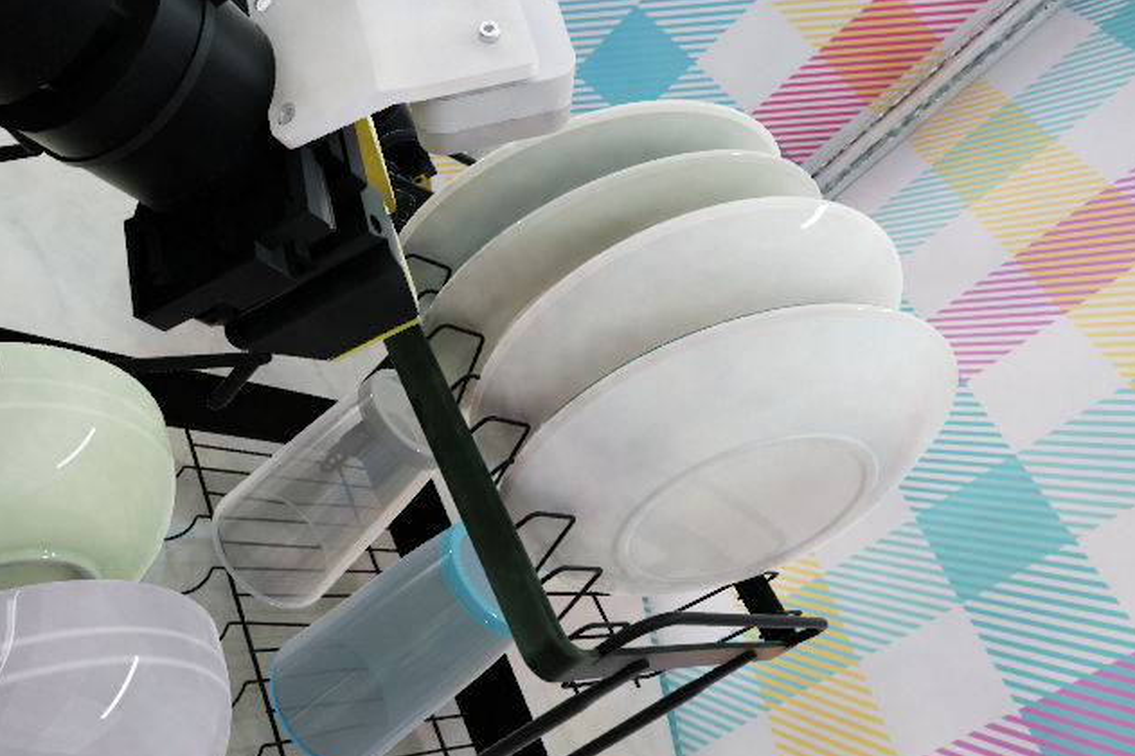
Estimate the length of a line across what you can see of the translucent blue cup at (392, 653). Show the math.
Physical size ≈ 7.4 cm
Opposite edges: (350, 595), (435, 711)
Size in pixels = √((435 − 350)² + (711 − 595)²) = 144 px
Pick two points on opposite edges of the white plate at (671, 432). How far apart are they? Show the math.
Physical size ≈ 15.7 cm
Opposite edges: (575, 522), (951, 349)
Size in pixels = √((951 − 575)² + (522 − 349)²) = 414 px
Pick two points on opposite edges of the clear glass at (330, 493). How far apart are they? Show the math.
Physical size ≈ 7.4 cm
Opposite edges: (288, 443), (372, 542)
Size in pixels = √((372 − 288)² + (542 − 443)²) = 130 px
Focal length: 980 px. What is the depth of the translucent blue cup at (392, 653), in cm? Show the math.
Distance from the camera = focal length × physical size / size in pixels = 980 × 7.4 / 144 = 50.4 cm
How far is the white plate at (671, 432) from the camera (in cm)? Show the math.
Distance from the camera = focal length × physical size / size in pixels = 980 × 15.7 / 414 = 37.2 cm
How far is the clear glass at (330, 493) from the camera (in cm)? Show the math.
Distance from the camera = focal length × physical size / size in pixels = 980 × 7.4 / 130 = 55.8 cm
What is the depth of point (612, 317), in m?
0.365
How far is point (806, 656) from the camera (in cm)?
78.4
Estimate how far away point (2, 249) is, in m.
0.642
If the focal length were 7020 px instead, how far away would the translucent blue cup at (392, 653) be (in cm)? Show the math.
Distance from the camera = focal length × physical size / size in pixels = 7020 × 7.4 / 144 = 360.8 cm
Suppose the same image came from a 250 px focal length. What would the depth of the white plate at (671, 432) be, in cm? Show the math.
Distance from the camera = focal length × physical size / size in pixels = 250 × 15.7 / 414 = 9.5 cm
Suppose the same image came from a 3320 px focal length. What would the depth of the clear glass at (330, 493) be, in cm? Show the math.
Distance from the camera = focal length × physical size / size in pixels = 3320 × 7.4 / 130 = 189.0 cm
